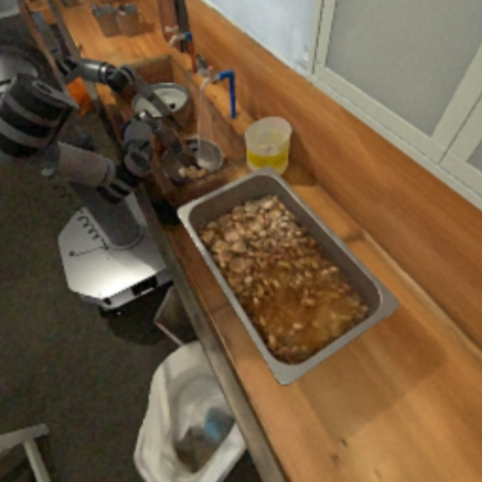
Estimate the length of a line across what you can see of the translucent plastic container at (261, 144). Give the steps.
Physical size: about 14.3 cm
Edges: (246, 143), (289, 146)
Size in the image = sqrt((289 - 246)^2 + (146 - 143)^2) = 43 px
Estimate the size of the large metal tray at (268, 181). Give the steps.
Physical size: about 53.0 cm
Edges: (240, 178), (341, 348)
Size in the image = sqrt((341 - 240)^2 + (348 - 178)^2) = 198 px
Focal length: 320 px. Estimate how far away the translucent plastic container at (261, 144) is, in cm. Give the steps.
Depth = focal length * physical size / size in the image = 320 * 14.3 / 43 = 106.4 cm
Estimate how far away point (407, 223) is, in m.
0.822
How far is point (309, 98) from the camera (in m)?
0.953
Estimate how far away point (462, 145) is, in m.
0.597
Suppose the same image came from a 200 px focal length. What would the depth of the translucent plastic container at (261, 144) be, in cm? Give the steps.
Depth = focal length * physical size / size in the image = 200 * 14.3 / 43 = 66.5 cm
